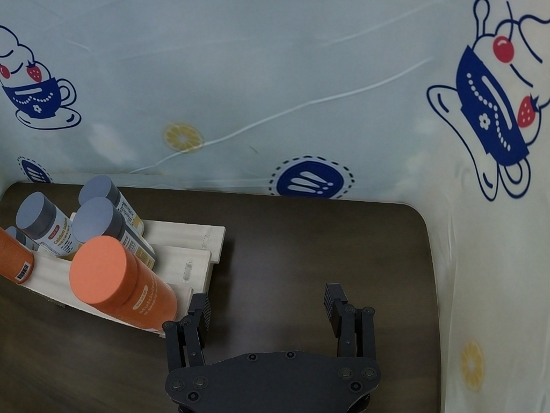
> Find the real distance, not the image one, between the spot at (335, 308) and the spot at (195, 271). (in cm)
21.2
> Need to know if the spot at (335, 308) is further from the camera than the spot at (339, 375). True or false?
True.
> If you stretched a string from the spot at (36, 330) straight to the spot at (79, 375), how long would it be, in cm?
13.2
